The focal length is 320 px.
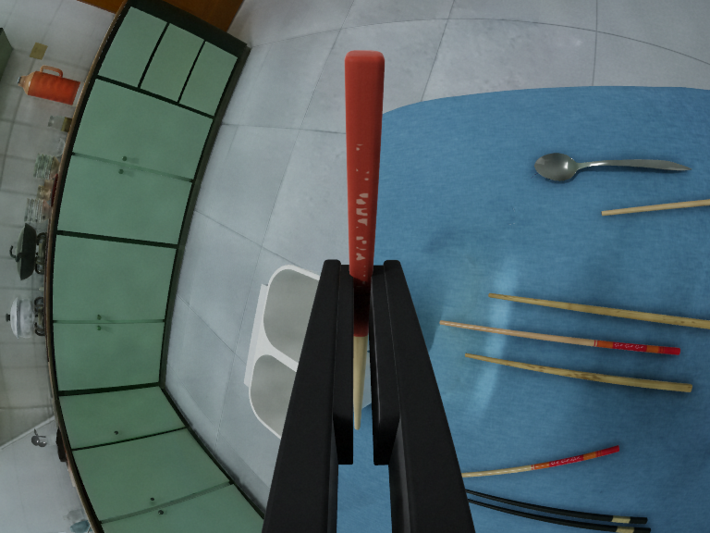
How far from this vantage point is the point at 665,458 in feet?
0.514

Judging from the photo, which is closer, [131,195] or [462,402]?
[462,402]

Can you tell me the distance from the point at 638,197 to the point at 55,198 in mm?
1759

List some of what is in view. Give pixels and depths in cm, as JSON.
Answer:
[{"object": "black chopstick", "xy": [578, 515], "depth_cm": 19.1}, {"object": "orange flask", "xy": [59, 86], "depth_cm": 83.7}, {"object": "red floral chopstick", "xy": [669, 351], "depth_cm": 17.1}, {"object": "plain bamboo chopstick", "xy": [617, 313], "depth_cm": 20.4}, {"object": "red handled chopstick", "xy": [364, 207], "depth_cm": 5.8}, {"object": "silver spoon", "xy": [550, 168], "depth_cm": 24.5}]

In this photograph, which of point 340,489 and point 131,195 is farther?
point 131,195

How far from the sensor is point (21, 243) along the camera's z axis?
3.262ft

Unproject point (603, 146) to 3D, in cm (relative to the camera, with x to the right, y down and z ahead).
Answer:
(22.3, -10.8, 21.8)

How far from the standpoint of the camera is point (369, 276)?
7.4 cm

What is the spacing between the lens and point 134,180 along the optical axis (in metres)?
1.271

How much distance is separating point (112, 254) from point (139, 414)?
901mm

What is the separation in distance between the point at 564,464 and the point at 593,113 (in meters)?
0.323

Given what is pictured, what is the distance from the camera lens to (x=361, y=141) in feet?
0.156

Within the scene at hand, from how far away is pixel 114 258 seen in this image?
1307mm

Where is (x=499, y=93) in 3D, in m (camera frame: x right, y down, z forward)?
(0.148, -0.176, 0.276)

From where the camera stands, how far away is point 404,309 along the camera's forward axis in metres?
0.064

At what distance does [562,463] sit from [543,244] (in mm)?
202

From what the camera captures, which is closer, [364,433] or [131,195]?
[364,433]

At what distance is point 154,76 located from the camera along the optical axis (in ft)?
3.742
